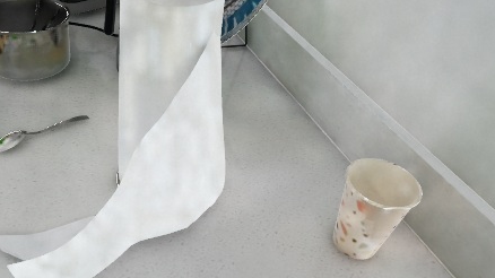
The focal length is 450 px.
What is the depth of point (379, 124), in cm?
66.3
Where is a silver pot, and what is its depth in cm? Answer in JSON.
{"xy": [10, 31], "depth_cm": 90.8}
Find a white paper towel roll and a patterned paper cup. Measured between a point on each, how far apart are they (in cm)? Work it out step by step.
White paper towel roll: at (173, 191), depth ≈ 48.4 cm
Patterned paper cup: at (380, 190), depth ≈ 58.3 cm
Gap across the image ≈ 26.5 cm
Depth gap = 58.3 - 48.4 = 9.9 cm
Total distance = sqrt(gap across the image^2 + depth gap^2) = sqrt(26.5^2 + 9.9^2) = 28.3 cm
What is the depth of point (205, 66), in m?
0.469
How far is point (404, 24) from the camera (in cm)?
62.5
